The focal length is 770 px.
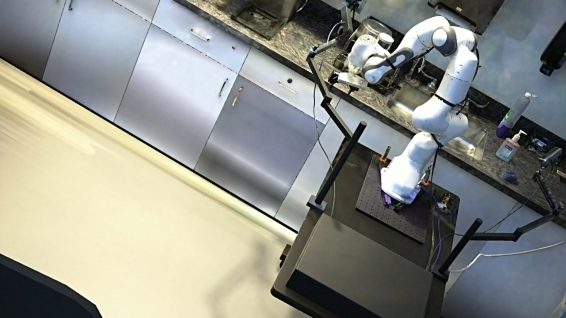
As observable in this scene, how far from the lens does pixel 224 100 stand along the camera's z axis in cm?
386.3

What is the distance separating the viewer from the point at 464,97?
3067mm

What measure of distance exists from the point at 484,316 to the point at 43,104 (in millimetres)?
2516

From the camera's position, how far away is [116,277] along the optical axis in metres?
3.319

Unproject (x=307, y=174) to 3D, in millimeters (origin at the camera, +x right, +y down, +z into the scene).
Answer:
(121, 79, 3891)

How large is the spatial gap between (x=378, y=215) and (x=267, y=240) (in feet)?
3.157

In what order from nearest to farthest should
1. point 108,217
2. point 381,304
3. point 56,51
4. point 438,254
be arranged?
point 381,304 < point 438,254 < point 108,217 < point 56,51

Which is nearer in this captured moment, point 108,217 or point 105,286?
point 105,286

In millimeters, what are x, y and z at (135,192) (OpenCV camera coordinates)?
(-723, 164, 3791)

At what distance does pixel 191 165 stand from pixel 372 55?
1.253 meters

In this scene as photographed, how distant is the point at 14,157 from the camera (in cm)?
363.5

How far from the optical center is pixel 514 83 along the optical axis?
3.984 metres

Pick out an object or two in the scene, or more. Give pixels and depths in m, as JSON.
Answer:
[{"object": "drawer", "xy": [269, 73], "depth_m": 3.720}, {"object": "cupboard", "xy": [84, 63], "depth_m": 4.033}, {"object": "white cable", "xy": [508, 254], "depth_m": 3.551}]

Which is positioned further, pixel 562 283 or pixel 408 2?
pixel 408 2

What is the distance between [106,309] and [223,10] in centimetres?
153.0

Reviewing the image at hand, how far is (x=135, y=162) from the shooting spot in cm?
397.1

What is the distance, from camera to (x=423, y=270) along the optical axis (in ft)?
9.188

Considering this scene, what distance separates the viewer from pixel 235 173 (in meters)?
4.022
